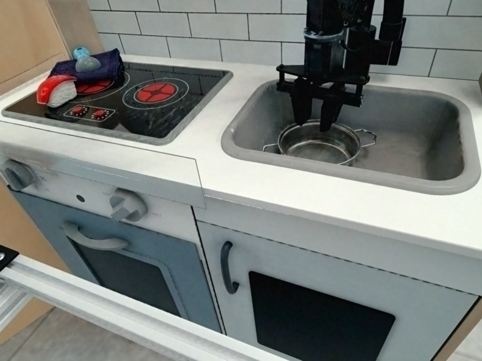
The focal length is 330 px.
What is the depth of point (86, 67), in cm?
49.2
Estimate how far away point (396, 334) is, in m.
0.348
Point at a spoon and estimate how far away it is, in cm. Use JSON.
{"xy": [80, 53], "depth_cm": 52.3}
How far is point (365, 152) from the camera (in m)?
0.419
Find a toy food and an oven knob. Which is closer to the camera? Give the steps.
Toy food: at (48, 95), depth ≈ 42.4 cm
Oven knob: at (133, 204), depth ≈ 36.4 cm
Depths: 36.4 < 42.4
Answer: oven knob
